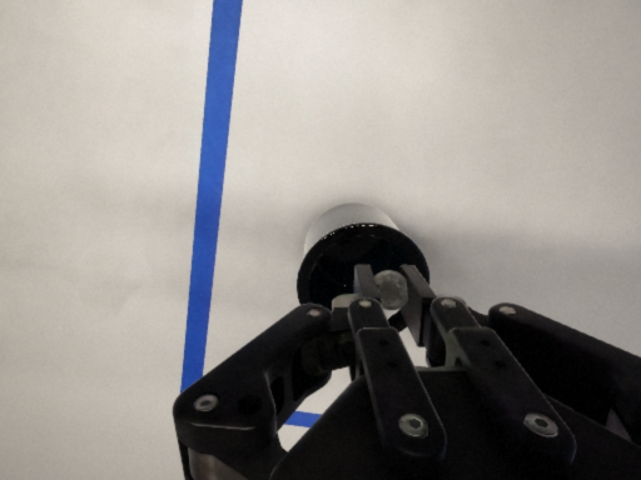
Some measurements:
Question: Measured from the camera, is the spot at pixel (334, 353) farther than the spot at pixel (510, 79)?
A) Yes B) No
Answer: B)

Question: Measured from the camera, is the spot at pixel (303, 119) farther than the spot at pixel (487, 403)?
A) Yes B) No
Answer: A)

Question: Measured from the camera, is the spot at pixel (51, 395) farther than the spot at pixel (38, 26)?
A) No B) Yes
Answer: B)

